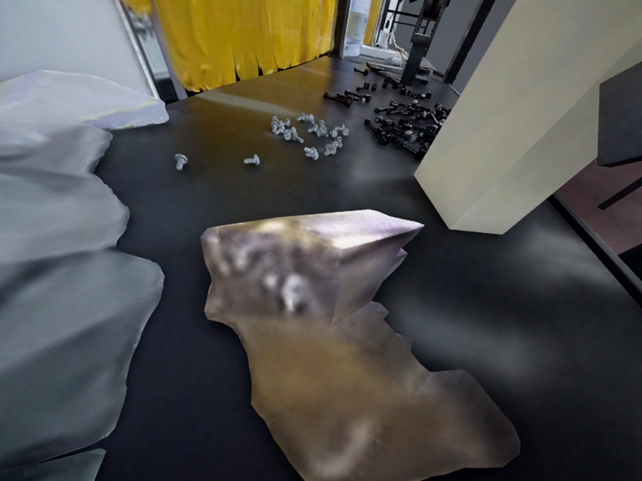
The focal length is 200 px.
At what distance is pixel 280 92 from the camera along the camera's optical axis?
292 millimetres

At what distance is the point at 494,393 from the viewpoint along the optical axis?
0.070 meters

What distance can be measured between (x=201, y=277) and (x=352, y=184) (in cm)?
11.6

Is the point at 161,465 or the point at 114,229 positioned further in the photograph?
the point at 114,229

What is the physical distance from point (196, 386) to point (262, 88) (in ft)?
1.175

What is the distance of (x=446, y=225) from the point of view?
0.130 m

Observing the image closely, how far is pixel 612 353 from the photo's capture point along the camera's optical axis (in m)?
0.086

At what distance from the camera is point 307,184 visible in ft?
0.463

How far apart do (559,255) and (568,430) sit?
10.9 cm

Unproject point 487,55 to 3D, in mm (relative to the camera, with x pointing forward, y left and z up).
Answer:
(111, -95, 105)

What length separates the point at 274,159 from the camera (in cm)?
15.8

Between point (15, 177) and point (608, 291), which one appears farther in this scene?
point (608, 291)

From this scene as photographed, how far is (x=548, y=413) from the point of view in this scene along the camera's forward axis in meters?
0.068

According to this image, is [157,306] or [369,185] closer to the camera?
[157,306]

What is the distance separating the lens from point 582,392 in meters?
0.074

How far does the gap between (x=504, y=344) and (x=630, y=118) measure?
82 mm

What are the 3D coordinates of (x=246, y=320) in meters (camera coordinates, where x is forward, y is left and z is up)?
(0.068, 0.026, -0.028)
